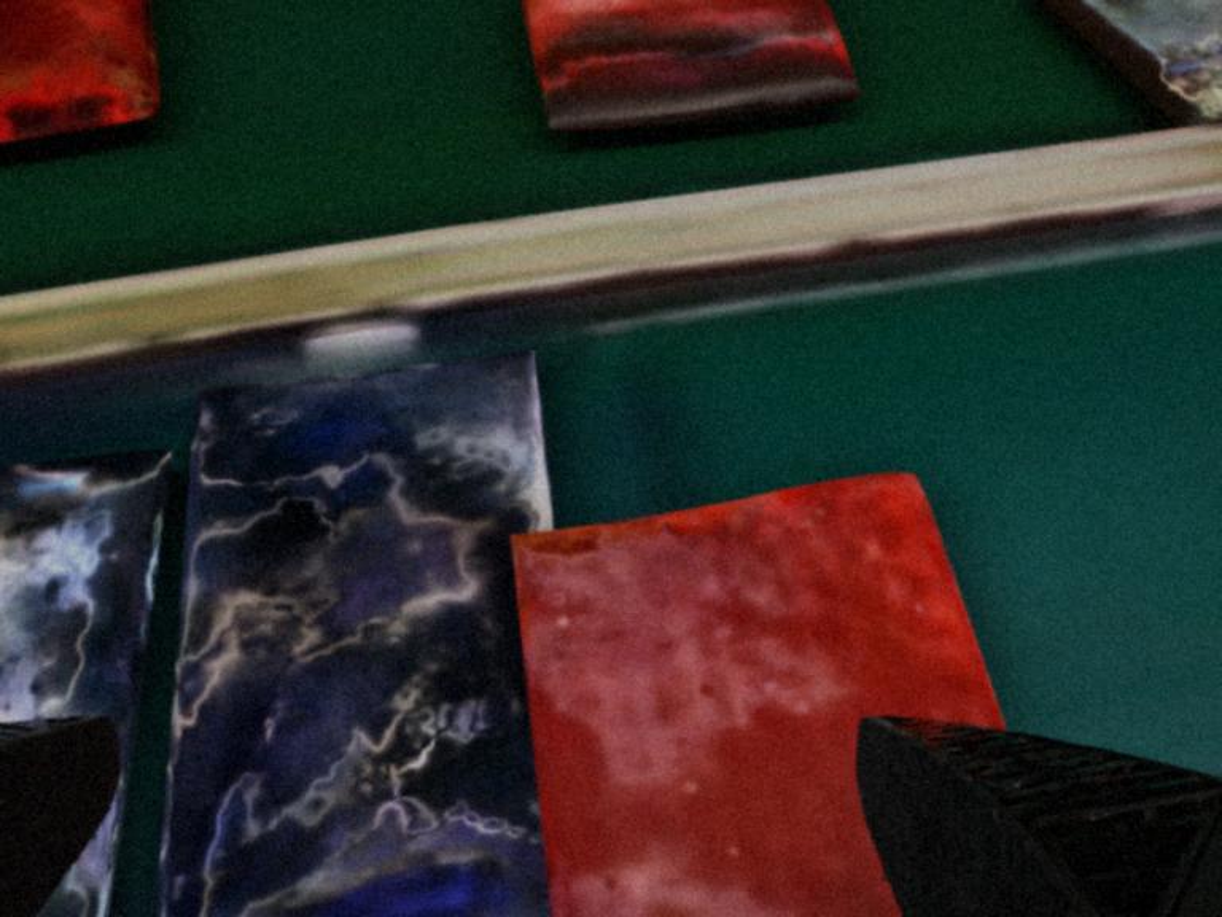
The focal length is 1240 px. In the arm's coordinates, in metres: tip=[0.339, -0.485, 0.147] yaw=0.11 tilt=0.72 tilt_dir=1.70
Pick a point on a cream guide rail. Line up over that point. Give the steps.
Cream guide rail: at (844, 202)
Spot straight below the gripper: (532, 837)
Error right in the picture ~ 0.076 m
Error up in the picture ~ 0.165 m
Picture right, in the arm's axes = (cos(yaw), sin(yaw)) = (cos(0.11), sin(0.11)) = (0.994, 0.110)
Picture up, in the arm's axes = (-sin(yaw), cos(yaw)) = (-0.110, 0.994)
Move = error right * picture right + error up * picture up = 0.076 * (0.994, 0.110) + 0.165 * (-0.110, 0.994) = (0.057, 0.172) m
New position = tip + move = (0.339, -0.485) + (0.057, 0.172) = (0.396, -0.313) m
Length of the move = sqrt(0.057**2 + 0.172**2) = 0.181 m
Lined up before the move (within 0.02 m)? 0.181 >= 0.02, so no
